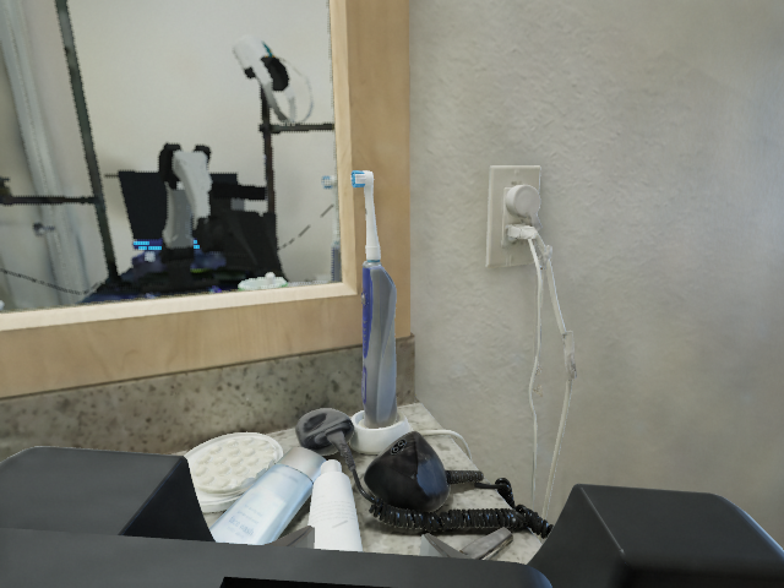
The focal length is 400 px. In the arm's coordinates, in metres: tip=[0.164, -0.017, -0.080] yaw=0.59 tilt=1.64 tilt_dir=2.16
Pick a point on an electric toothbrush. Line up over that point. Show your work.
Electric toothbrush: at (379, 369)
Where the gripper would land: (369, 573)
Gap right in the picture ≈ -0.004 m
Gap up in the picture ≈ 0.212 m
Picture right, in the arm's axes = (cos(yaw), sin(yaw)) = (cos(0.59), sin(0.59)) = (0.831, 0.556)
Picture up, in the arm's axes = (-sin(yaw), cos(yaw)) = (-0.556, 0.831)
Move = gap right * picture right + gap up * picture up = -0.004 * (0.831, 0.556) + 0.212 * (-0.556, 0.831) = (-0.121, 0.174) m
Goal = tip + move = (0.164, -0.017) + (-0.121, 0.174) = (0.043, 0.157) m
Length of the move = sqrt((-0.121)^2 + 0.174^2) = 0.212 m
Already lined up (within 0.02 m)? 0.212 >= 0.02, so no
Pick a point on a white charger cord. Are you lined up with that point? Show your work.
White charger cord: at (526, 229)
Where the gripper would land: (369, 573)
Gap right in the picture ≈ 0.155 m
Gap up in the picture ≈ 0.323 m
Picture right, in the arm's axes = (cos(yaw), sin(yaw)) = (cos(0.59), sin(0.59)) = (0.831, 0.556)
Picture up, in the arm's axes = (-sin(yaw), cos(yaw)) = (-0.556, 0.831)
Move = gap right * picture right + gap up * picture up = 0.155 * (0.831, 0.556) + 0.323 * (-0.556, 0.831) = (-0.051, 0.355) m
Goal = tip + move = (0.164, -0.017) + (-0.051, 0.355) = (0.113, 0.338) m
Length of the move = sqrt((-0.051)^2 + 0.355^2) = 0.359 m
Lined up (within 0.02 m)? 0.359 >= 0.02, so no
